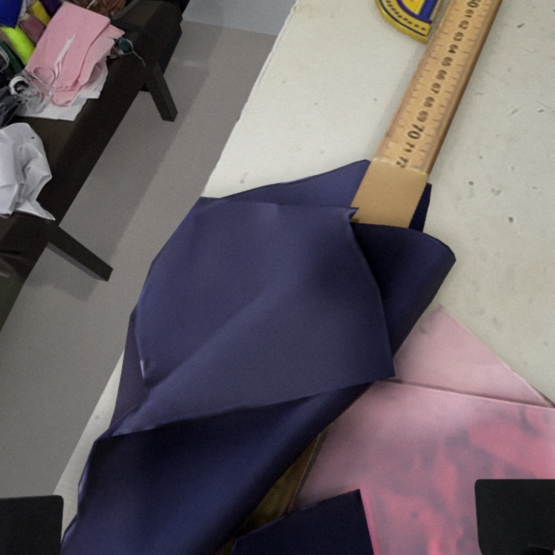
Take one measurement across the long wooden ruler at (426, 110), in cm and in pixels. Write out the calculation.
True span: about 2.8 cm
Edges: (401, 100), (452, 122)
Span in pixels = sqrt((452 - 401)^2 + (122 - 100)^2) = 56 px
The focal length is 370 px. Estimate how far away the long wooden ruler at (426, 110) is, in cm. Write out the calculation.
Distance = focal length * true span / span in pixels = 370 * 2.8 / 56 = 18.5 cm
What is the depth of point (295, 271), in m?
0.149
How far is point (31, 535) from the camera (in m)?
0.069
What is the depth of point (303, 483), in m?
0.141
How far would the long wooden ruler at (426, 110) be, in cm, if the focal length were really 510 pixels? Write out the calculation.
Distance = focal length * true span / span in pixels = 510 * 2.8 / 56 = 25.5 cm
